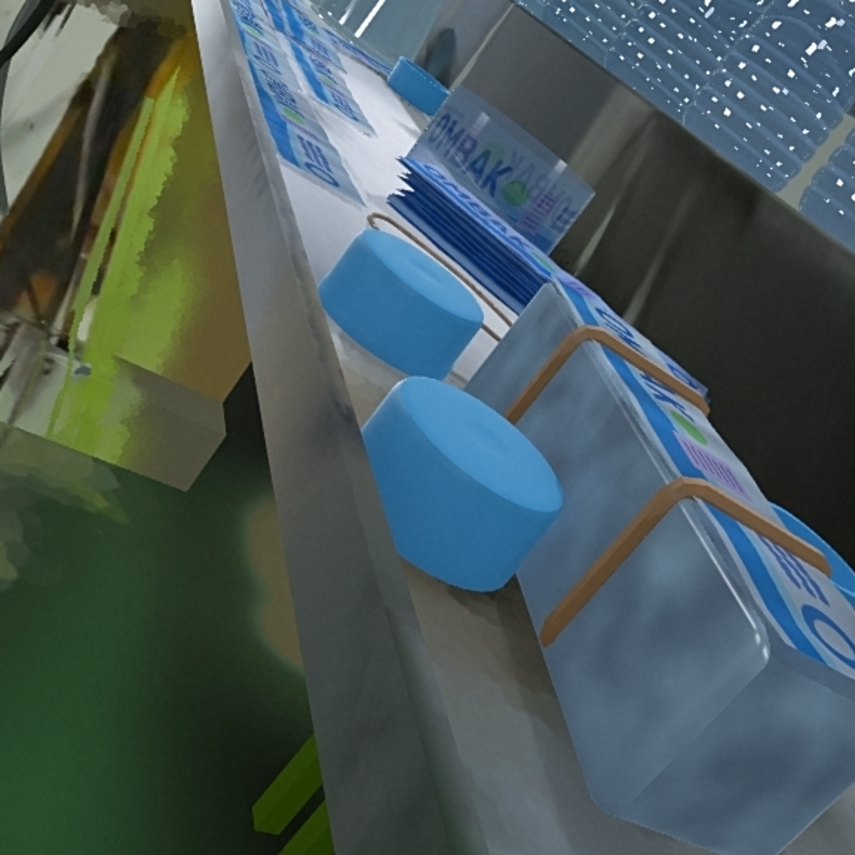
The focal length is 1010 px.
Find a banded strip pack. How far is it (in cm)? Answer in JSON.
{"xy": [647, 665], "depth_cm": 12.9}
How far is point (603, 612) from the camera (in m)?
0.141
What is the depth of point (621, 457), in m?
0.155
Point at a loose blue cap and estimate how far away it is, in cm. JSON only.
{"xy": [475, 486], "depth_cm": 14.2}
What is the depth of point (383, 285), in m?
0.200
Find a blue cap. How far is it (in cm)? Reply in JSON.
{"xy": [420, 82], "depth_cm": 55.2}
